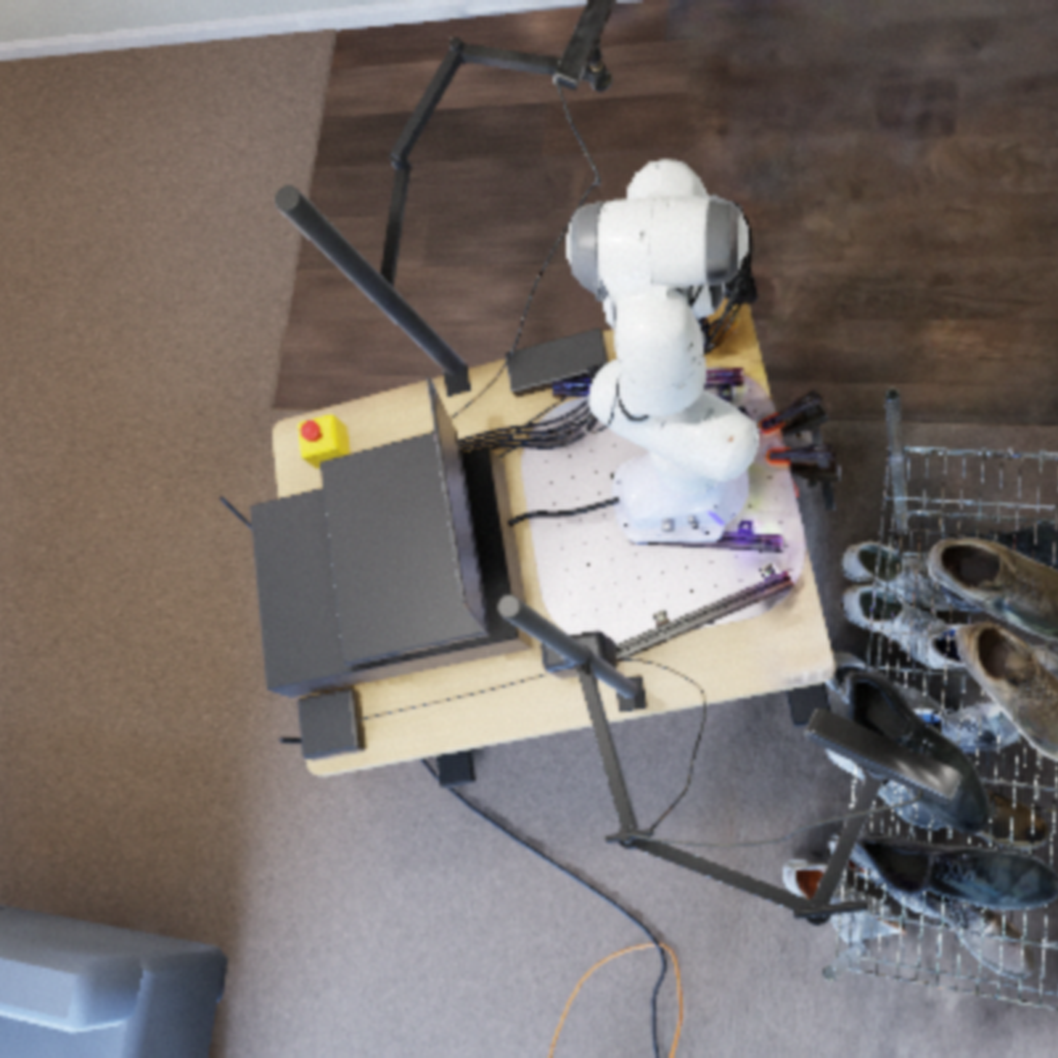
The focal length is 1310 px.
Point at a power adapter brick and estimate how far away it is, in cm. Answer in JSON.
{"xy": [527, 363], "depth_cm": 235.2}
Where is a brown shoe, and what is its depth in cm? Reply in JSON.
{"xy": [985, 562], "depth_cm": 219.9}
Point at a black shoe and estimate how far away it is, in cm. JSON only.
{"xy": [935, 868], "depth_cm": 204.9}
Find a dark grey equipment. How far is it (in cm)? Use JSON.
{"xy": [387, 572], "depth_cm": 221.6}
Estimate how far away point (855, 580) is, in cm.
286.5
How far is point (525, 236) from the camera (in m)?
3.367
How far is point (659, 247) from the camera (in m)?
1.570
